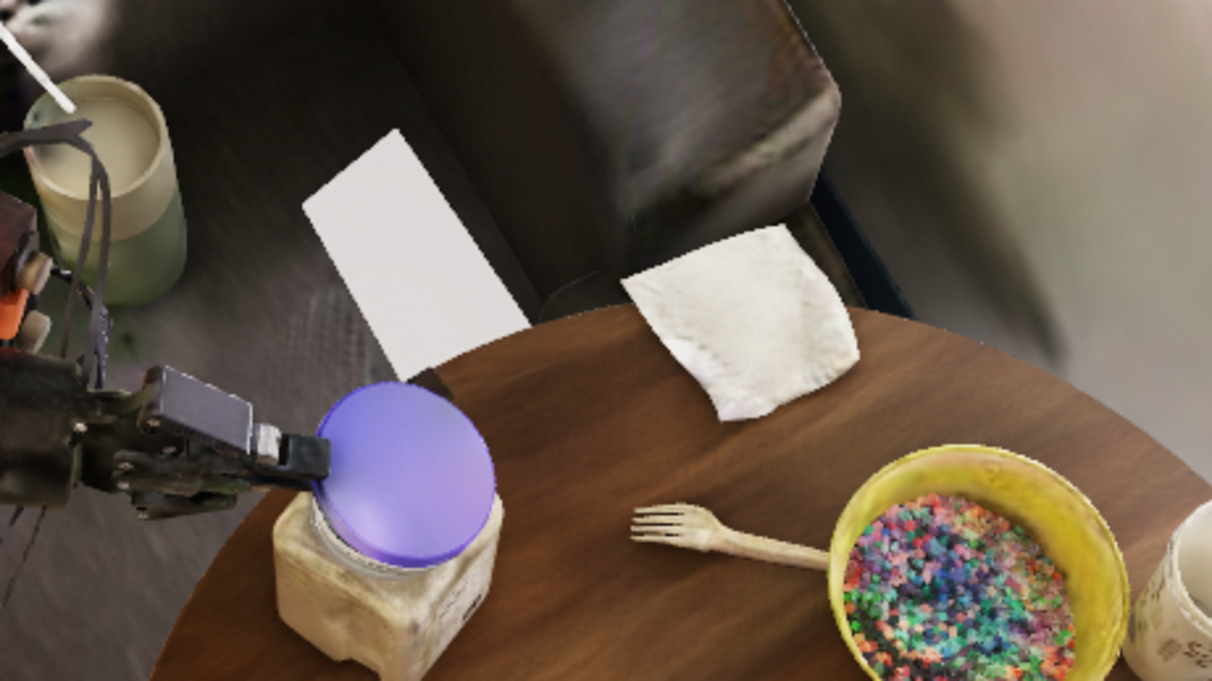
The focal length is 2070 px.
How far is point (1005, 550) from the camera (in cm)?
123.7
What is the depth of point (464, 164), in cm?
214.3
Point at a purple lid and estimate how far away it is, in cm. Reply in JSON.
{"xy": [395, 511], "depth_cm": 106.1}
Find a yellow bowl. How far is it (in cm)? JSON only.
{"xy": [1042, 514], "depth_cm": 123.6}
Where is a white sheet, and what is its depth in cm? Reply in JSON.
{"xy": [774, 345], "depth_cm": 130.1}
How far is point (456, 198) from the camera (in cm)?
214.1
